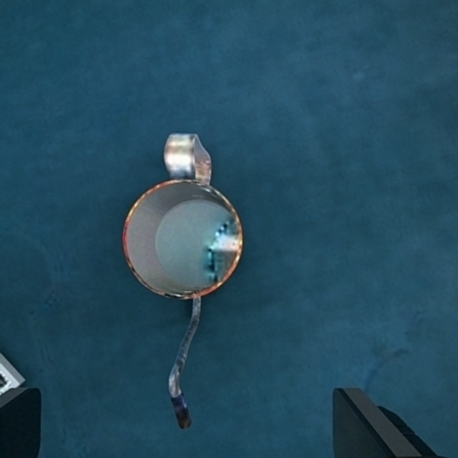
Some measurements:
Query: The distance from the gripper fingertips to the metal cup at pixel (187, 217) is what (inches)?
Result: roughly 6.9 inches
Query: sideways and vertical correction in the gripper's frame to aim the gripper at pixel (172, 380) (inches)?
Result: 0.7 inches to the left, then 0.8 inches down
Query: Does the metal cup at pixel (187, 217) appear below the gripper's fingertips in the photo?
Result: no
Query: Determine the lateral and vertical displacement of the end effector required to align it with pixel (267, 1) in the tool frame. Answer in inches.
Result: 1.7 inches to the right, then 9.4 inches up
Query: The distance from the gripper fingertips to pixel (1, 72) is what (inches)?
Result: roughly 11.6 inches
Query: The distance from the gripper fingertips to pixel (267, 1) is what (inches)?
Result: roughly 11.5 inches
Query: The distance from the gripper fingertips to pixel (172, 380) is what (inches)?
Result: roughly 3.3 inches
